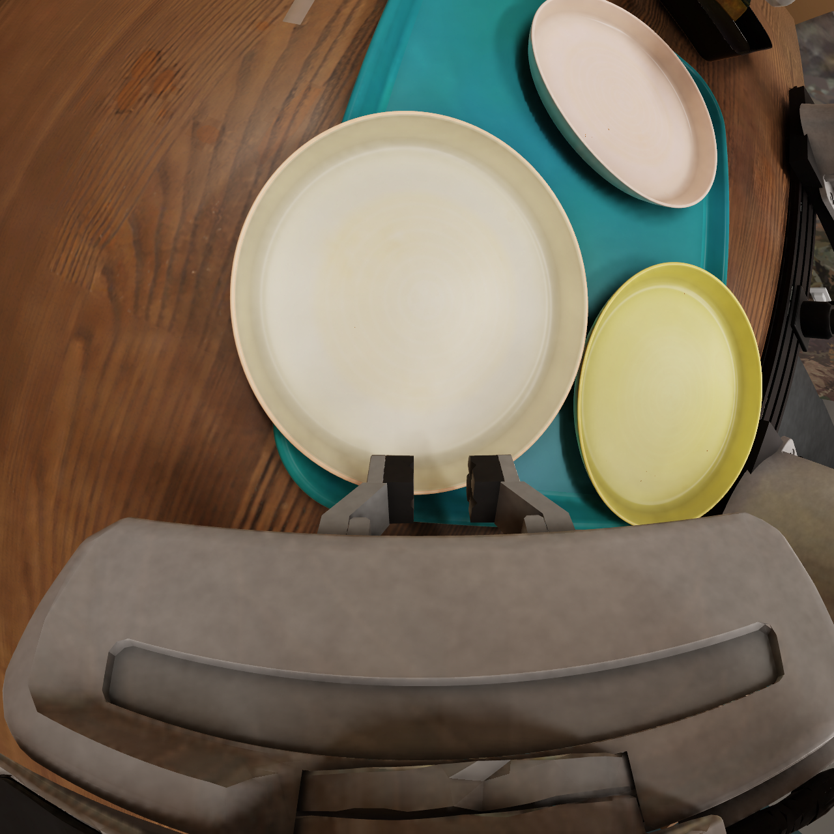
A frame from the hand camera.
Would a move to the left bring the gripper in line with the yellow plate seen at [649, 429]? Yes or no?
no
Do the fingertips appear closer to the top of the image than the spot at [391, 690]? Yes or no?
yes
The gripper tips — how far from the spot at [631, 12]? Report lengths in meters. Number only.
0.437
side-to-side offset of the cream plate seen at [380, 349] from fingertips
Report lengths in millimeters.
25 left
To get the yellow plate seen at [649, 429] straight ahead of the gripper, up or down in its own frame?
down
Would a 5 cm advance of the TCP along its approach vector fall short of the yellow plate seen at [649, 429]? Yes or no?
yes
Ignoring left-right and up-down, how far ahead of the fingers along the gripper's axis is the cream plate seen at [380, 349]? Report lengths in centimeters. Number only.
6.6
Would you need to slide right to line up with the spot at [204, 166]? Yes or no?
no
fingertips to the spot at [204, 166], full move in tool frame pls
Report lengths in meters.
0.117 left, 0.116 up, 0.092 forward
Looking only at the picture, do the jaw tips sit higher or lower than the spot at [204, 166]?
lower
